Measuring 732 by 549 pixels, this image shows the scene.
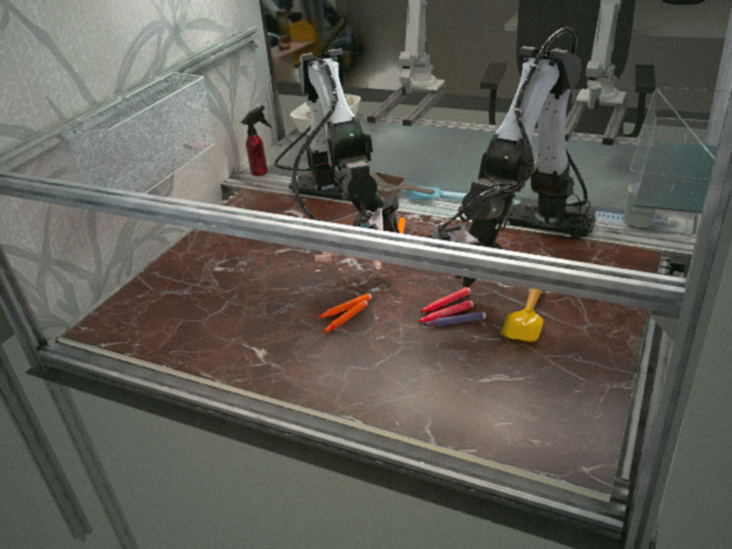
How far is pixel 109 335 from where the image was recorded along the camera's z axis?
140.3 centimetres

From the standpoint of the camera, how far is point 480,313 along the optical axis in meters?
1.341

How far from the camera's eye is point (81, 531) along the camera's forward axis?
187.2cm

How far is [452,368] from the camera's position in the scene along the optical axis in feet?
4.063

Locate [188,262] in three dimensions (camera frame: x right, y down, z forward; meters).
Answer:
(-0.424, -0.029, 1.619)

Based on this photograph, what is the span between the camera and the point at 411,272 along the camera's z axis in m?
1.507

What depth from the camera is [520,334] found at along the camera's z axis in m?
1.294

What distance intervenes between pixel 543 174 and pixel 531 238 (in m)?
0.157

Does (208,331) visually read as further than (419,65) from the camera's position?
No

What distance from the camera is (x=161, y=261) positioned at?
64.28 inches

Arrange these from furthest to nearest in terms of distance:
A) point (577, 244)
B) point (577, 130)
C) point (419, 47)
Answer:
point (577, 130) → point (419, 47) → point (577, 244)

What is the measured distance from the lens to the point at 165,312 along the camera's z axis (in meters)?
1.455

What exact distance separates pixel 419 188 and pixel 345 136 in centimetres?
44.7

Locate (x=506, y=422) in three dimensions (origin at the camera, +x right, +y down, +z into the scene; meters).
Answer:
(0.231, 0.244, 1.120)

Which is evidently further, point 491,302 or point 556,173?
point 556,173

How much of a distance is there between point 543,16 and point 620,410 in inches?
85.77

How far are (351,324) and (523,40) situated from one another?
6.601 feet
